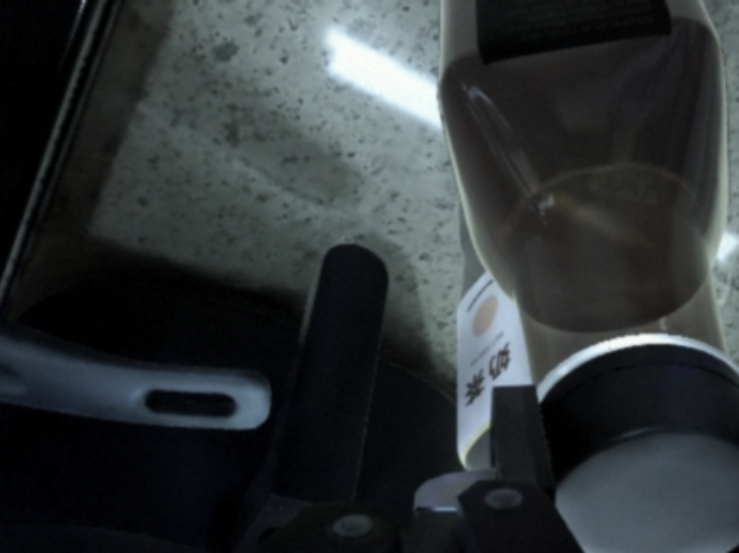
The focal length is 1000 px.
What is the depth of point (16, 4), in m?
0.349
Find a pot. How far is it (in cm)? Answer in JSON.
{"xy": [41, 376], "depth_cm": 33.3}
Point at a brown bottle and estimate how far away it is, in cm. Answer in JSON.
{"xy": [586, 228], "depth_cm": 18.4}
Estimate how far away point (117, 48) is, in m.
0.416
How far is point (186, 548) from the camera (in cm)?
39.1
